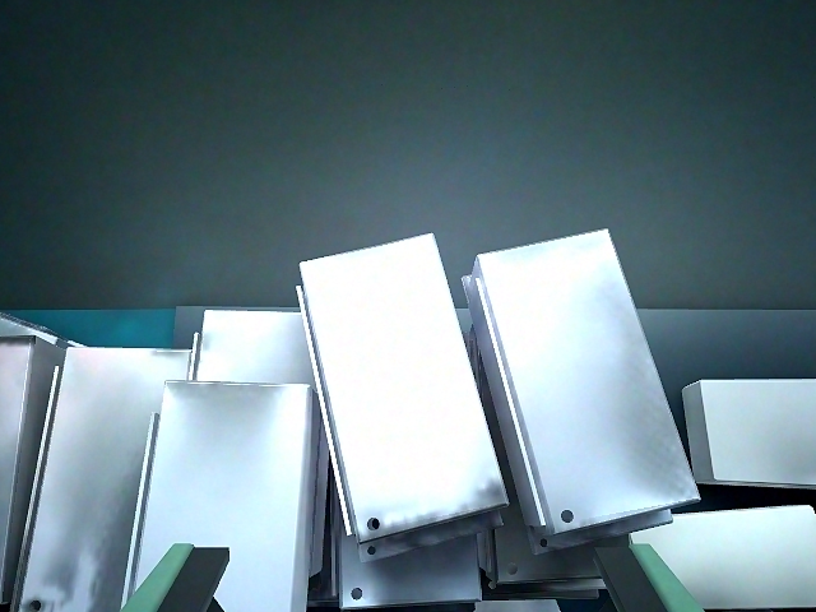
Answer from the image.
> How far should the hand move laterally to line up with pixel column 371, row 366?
Left 0.5 inches
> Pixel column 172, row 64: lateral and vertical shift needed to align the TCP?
Left 6.6 inches, then up 6.4 inches
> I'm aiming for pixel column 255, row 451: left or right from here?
Left
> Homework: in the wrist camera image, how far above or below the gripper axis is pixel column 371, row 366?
Up 0.9 inches
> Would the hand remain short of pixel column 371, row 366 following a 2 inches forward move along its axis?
Yep
